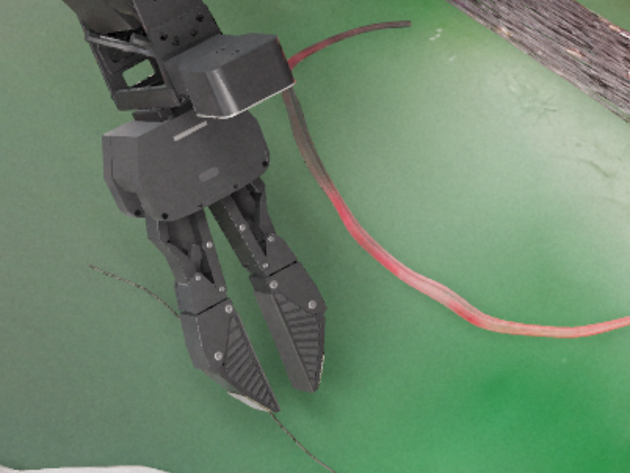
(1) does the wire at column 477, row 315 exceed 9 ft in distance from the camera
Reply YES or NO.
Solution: NO
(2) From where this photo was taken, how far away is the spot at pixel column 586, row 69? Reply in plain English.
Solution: Around 5.9 ft.
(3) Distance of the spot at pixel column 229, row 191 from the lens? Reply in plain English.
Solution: Somewhere near 5.0 ft.
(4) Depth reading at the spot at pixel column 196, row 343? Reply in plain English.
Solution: It's 5.1 ft away.
